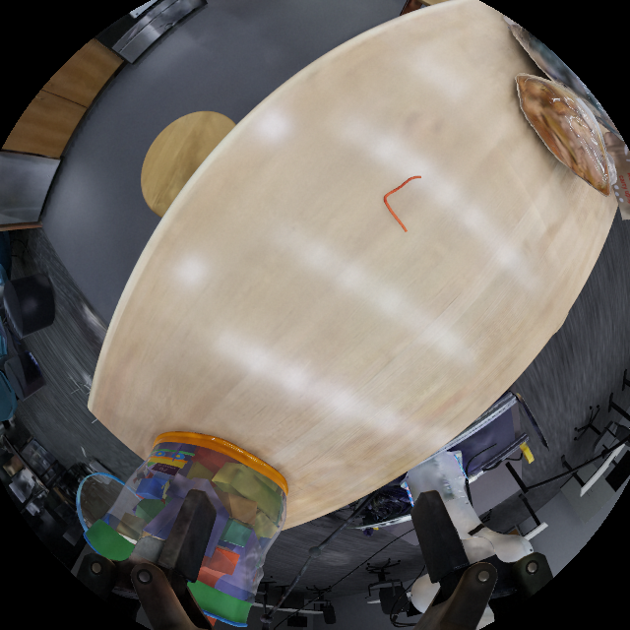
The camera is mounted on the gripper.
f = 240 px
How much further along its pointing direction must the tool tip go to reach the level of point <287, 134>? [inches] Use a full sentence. The approach-axis offset between the TCP and point <287, 134> is 8 inches.
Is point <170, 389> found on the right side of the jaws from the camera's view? No.
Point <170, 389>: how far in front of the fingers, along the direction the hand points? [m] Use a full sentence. Counting only the direction the gripper points, point <170, 389> is ahead of the jaw tips by 0.22 metres.
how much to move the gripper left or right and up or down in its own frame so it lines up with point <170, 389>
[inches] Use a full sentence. Move the gripper 9 inches to the left and 4 inches down.
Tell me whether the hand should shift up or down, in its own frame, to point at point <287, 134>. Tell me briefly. You'd move up.
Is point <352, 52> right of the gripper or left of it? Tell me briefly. Point <352, 52> is positioned to the gripper's right.
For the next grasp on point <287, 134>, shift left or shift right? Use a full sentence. With respect to the fingers, point <287, 134> is located on the left.
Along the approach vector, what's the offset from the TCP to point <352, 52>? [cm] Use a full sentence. Along where the gripper points, the separation between its tips and point <352, 52> is 21 centimetres.
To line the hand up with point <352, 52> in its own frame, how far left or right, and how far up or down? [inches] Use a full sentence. Move the gripper 2 inches to the right and 15 inches up.
